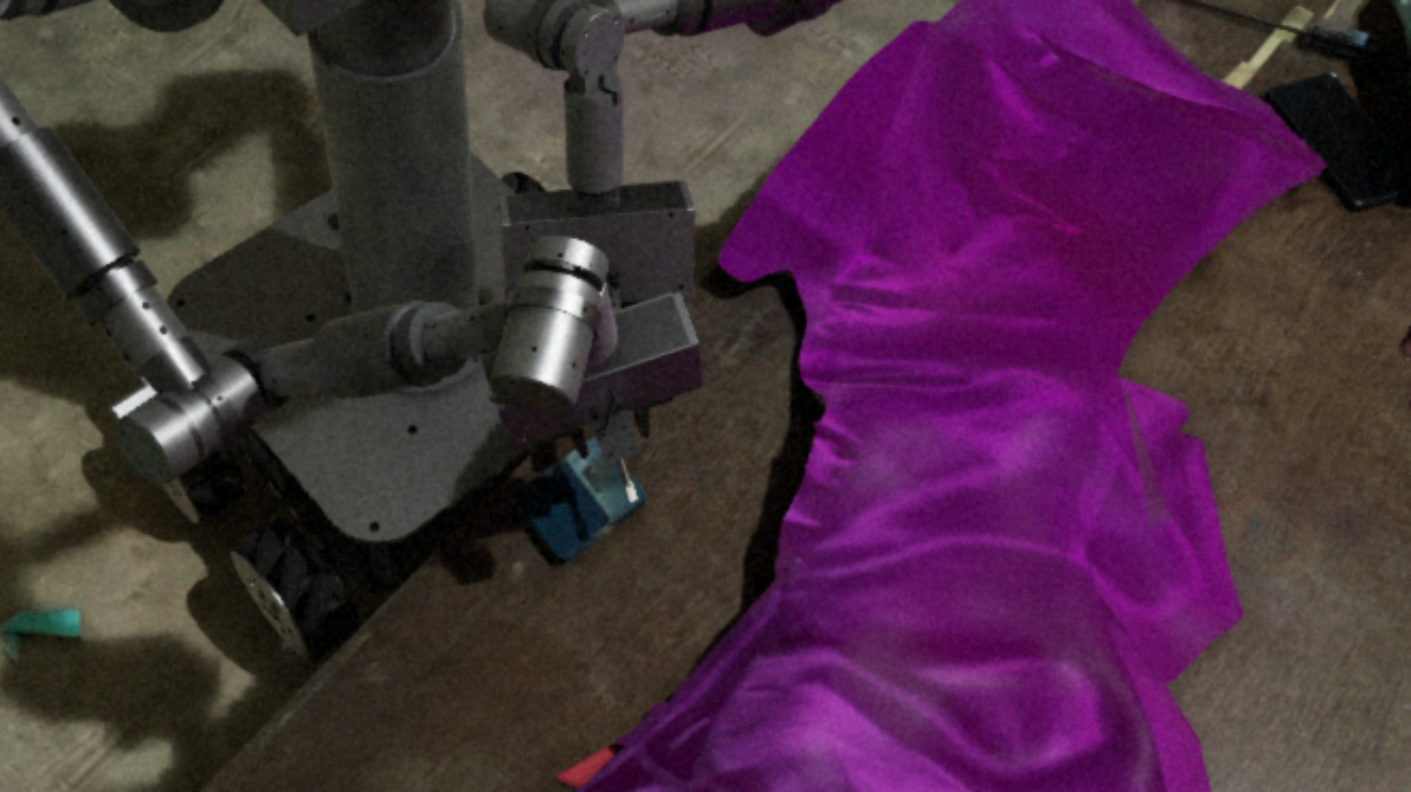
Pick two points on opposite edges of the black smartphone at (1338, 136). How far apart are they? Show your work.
Real size: about 16.3 cm
Opposite edges: (1296, 81), (1389, 203)
Apparent size = sqrt((1389 - 1296)^2 + (203 - 81)^2) = 153 px
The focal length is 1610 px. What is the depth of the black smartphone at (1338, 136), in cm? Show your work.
Depth = focal length * real size / apparent size = 1610 * 16.3 / 153 = 171.5 cm
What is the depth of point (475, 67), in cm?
274.9
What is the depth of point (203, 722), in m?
2.092
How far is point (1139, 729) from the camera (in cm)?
120.6
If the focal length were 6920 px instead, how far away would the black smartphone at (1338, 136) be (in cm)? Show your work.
Depth = focal length * real size / apparent size = 6920 * 16.3 / 153 = 737.2 cm
